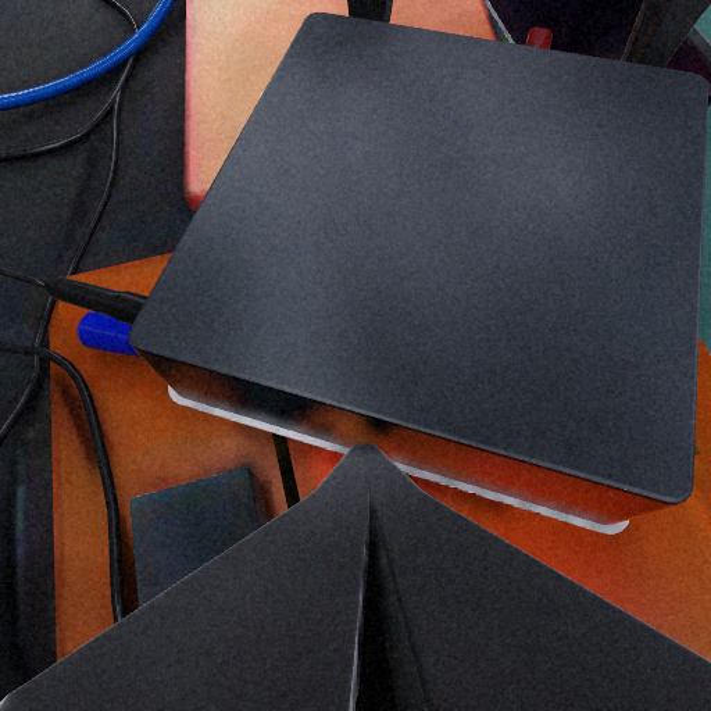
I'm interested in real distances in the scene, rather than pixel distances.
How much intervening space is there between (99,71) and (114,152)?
0.149 feet

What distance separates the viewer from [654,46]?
126 mm

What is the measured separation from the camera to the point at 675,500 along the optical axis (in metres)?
0.081

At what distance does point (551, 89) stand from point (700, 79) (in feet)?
0.116

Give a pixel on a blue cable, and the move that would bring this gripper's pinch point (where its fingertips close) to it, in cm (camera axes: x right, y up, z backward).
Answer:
(10, 99), offset (-13.9, 12.5, -10.1)

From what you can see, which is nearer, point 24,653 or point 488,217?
point 488,217

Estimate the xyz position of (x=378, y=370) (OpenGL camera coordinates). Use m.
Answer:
(0.004, -0.003, -0.092)

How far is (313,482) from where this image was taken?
0.146 metres

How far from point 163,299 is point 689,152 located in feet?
0.383

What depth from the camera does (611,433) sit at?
0.086m

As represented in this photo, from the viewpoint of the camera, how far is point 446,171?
112 mm

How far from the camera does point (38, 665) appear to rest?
0.132 metres

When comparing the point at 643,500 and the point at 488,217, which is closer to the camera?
the point at 643,500

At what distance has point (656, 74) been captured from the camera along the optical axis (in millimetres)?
123

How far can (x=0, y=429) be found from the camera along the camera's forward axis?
14.9cm

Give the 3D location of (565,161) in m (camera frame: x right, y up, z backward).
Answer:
(0.046, 0.043, -0.112)

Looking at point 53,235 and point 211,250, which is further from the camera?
point 53,235

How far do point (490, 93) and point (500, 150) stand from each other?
1.9 cm
